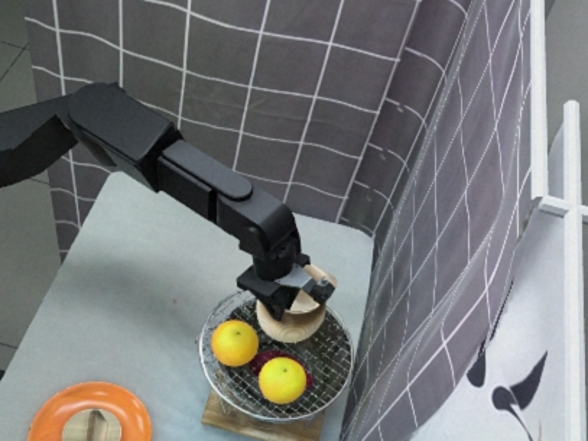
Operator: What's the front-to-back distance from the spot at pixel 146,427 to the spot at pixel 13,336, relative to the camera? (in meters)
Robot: 0.90 m
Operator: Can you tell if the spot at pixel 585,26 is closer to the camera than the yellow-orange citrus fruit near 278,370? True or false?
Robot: false
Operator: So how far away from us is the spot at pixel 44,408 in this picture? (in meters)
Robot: 1.31 m
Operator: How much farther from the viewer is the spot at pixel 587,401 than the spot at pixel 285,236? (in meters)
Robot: 0.24 m
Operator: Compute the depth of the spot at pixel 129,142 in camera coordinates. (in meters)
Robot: 1.11 m
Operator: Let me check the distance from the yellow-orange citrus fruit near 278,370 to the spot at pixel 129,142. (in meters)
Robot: 0.41 m
